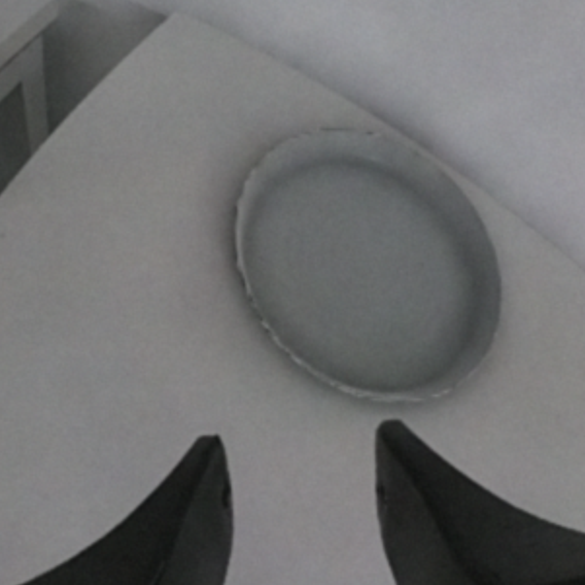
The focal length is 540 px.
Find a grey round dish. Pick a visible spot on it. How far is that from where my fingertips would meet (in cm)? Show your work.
Where the fingertips would meet: at (301, 465), depth ≈ 12.1 cm
Grey round dish: at (416, 292), depth ≈ 34.2 cm
Ahead = object depth - fingertip depth = 34.2 - 12.1 = 22.1 cm
Right of the fingertips ≈ 8.1 cm
Down from the fingertips ≈ -7.2 cm
Straight-line distance = √(ahead² + right² + down²) = √(22.1² + 8.1² + (-7.2)²) = 24.6 cm
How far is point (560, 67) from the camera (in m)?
0.27
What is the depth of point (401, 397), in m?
0.30
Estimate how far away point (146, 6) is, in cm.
35.2
